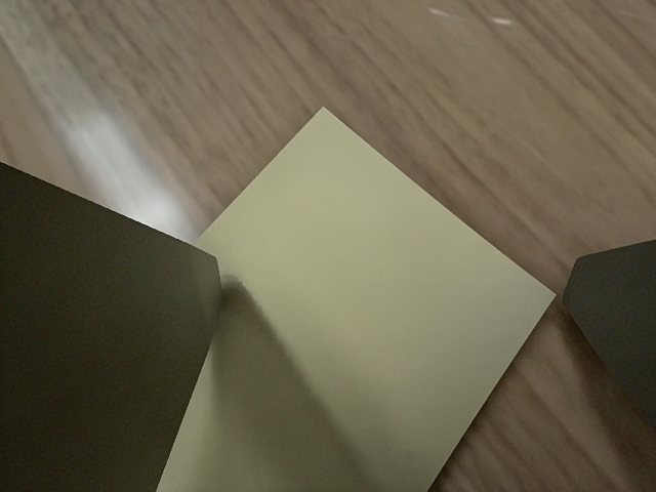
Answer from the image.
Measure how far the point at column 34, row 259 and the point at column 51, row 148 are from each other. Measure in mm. roughly 91 mm
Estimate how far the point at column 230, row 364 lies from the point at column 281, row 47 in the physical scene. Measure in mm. It comes to 84 mm.
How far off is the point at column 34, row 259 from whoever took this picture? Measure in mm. Somewhere near 38 mm.
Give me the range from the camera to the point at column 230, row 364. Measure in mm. That's 97 mm.
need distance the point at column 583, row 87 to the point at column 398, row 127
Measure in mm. approx 53 mm
